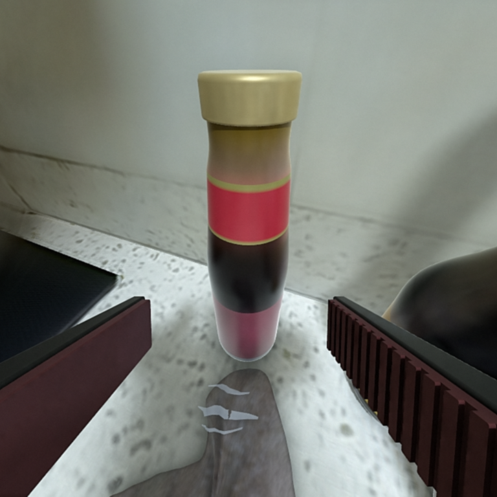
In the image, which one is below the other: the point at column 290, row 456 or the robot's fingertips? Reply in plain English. In the image, the point at column 290, row 456 is below the robot's fingertips.
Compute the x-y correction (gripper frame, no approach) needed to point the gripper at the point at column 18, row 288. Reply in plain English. It's 25.2 centimetres left and 2.2 centimetres down in the gripper's frame.
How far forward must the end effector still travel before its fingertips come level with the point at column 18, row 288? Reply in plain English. Roughly 12.9 centimetres ahead of the tips.
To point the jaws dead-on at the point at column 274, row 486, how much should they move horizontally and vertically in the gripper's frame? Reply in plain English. Jog 2.0 centimetres right and 10.7 centimetres down.
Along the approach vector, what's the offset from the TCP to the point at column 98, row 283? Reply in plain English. 13.3 centimetres or so.
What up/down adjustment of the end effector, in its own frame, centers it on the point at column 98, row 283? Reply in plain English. The TCP, moving up or down in the end effector's frame to center on the point at column 98, row 283, needs to go 1.8 centimetres down.
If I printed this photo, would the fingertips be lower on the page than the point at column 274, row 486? No.
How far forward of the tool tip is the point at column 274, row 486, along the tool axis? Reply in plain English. 1.4 centimetres in the pointing direction.
